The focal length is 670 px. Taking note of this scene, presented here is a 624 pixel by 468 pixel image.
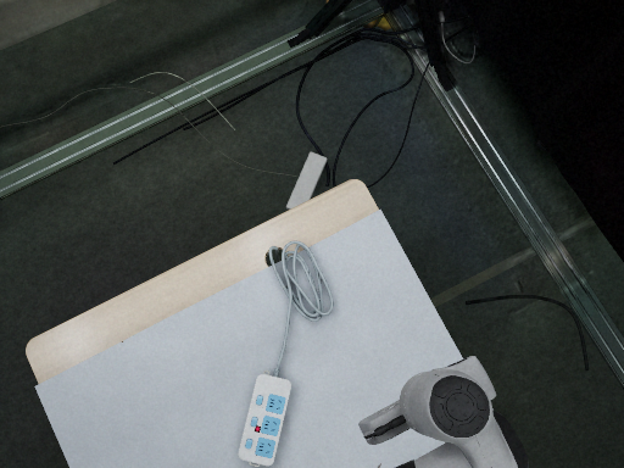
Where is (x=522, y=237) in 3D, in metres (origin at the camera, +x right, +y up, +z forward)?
(0.658, -0.010, 2.101)

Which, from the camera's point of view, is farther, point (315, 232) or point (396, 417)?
point (315, 232)

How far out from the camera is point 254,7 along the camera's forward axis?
2.25m

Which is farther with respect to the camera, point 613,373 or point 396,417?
point 613,373

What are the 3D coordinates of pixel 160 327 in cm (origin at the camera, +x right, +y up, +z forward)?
(-31.2, -19.2, 138.3)

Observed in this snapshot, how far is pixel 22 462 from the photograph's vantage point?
6.305 ft

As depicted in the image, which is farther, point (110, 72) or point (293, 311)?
point (110, 72)

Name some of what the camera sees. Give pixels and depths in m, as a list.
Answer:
- white power strip (257, 423): 1.317 m
- grey coiled power cord (312, 313): 1.383 m

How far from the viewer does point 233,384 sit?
136.1 cm

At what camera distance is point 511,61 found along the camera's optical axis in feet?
7.10

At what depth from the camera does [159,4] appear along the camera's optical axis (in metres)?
2.25

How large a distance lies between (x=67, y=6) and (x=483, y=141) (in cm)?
144.3

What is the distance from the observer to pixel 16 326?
2.01 metres

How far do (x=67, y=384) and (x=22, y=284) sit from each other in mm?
795

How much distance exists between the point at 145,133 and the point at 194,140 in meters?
0.16

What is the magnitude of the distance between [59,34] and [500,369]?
69.70 inches

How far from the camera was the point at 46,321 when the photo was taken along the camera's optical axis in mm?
2011

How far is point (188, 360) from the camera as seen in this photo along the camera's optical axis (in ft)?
4.49
